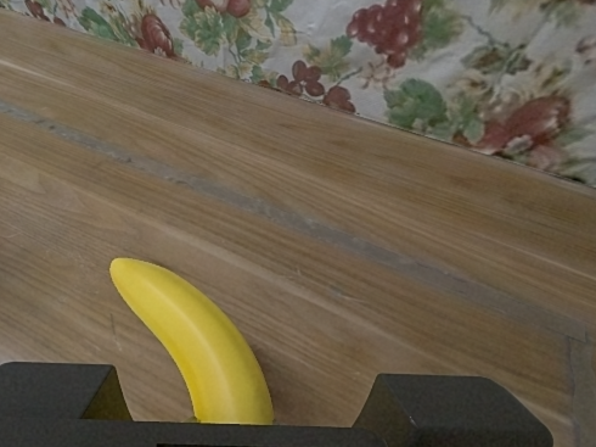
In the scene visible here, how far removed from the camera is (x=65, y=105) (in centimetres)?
43.8

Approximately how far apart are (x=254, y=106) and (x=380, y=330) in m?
0.387

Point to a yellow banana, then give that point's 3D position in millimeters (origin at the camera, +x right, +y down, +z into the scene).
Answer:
(198,341), at (-49, 57, 139)

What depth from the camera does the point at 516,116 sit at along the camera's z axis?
500 millimetres

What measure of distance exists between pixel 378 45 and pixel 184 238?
371 mm

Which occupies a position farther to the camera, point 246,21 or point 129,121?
point 246,21

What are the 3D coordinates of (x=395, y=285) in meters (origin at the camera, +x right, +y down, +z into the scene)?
(0.092, 0.066, 0.340)

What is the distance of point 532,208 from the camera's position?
0.464 meters

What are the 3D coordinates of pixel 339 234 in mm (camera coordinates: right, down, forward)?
(41, 16, 371)

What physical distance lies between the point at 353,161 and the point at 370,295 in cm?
20.9

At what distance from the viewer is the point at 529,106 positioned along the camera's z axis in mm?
490

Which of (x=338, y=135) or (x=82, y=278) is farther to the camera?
(x=338, y=135)

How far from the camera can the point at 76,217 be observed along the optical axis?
30.9cm

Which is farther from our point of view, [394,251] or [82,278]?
[394,251]

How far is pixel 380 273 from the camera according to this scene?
0.346 m

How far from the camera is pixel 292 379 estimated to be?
25.2cm

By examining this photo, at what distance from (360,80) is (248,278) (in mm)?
364

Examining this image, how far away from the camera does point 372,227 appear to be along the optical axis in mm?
389
